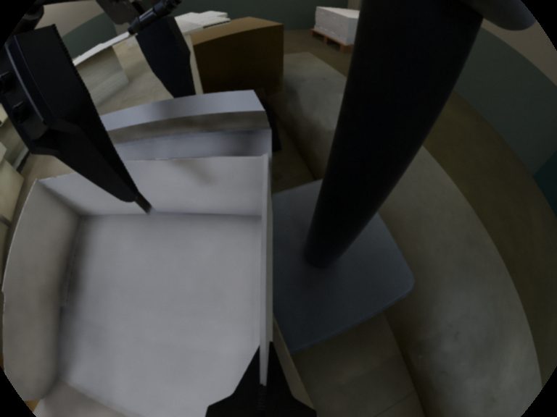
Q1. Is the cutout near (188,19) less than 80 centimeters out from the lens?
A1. Yes.

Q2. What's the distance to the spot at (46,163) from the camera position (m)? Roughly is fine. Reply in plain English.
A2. The spot at (46,163) lies at roughly 0.17 meters from the camera.

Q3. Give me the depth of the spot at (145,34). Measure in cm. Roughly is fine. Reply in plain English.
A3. From the lens, the spot at (145,34) is about 7 centimeters away.

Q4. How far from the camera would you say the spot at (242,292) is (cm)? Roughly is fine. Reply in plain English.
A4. The spot at (242,292) lies at roughly 11 centimeters from the camera.

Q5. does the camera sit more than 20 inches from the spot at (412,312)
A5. Yes.

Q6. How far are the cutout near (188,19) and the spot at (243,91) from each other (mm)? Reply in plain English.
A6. Straight-line distance, the cutout near (188,19) to the spot at (243,91): 691 millimeters.

